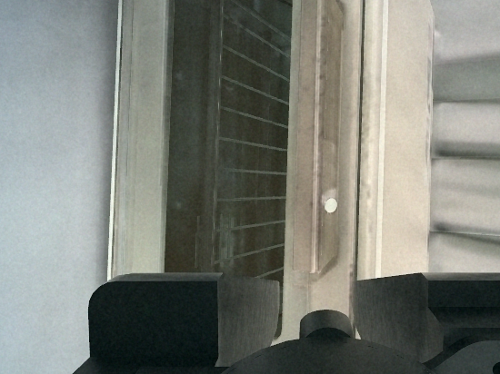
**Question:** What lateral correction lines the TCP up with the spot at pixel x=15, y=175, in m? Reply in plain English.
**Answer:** In the left-right direction, the spot at pixel x=15, y=175 is displaced from the claw by 0.176 metres left.

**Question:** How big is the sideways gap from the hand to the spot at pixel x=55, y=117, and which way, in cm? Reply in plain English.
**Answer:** The off-center distance of the spot at pixel x=55, y=117 from the gripper centerline is 16.6 centimetres left.

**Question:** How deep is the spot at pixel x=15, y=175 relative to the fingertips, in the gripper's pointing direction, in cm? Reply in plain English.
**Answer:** The remaining forward travel before the fingers are even with the spot at pixel x=15, y=175 is 7.8 centimetres.

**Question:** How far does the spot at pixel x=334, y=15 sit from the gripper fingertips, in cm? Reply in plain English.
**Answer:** The gap between the jaw tips and the spot at pixel x=334, y=15 is about 12.6 centimetres.

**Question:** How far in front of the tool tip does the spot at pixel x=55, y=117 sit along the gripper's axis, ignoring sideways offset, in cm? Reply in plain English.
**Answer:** Along the gripper's pointing direction, the spot at pixel x=55, y=117 lies ahead of the fingertips by 10.2 centimetres.

